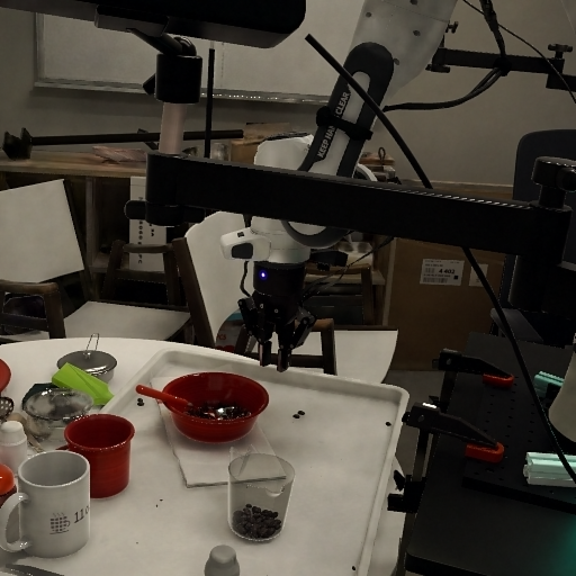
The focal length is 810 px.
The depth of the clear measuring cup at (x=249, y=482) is 1.1 metres.
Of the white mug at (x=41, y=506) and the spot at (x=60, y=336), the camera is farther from the spot at (x=60, y=336).
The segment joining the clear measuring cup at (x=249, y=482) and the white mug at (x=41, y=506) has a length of 0.3 metres.
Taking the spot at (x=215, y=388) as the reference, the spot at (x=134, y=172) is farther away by 1.3 metres.
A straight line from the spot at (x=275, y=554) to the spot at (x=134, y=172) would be 1.9 metres long.
